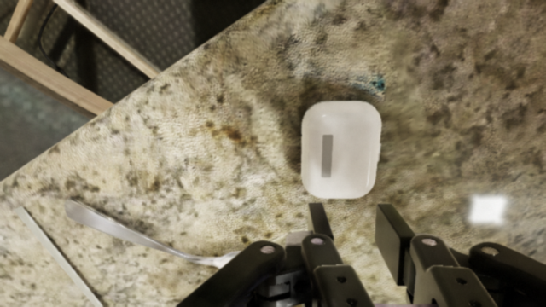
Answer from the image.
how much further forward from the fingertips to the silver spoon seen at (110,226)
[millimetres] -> 45 millimetres
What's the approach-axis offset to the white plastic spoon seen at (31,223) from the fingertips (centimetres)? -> 5.2 centimetres
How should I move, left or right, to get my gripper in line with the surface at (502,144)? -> right
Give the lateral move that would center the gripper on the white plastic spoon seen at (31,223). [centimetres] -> 21.6 centimetres left
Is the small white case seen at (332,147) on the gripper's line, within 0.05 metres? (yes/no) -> yes
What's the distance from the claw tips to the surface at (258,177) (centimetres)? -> 7.1 centimetres
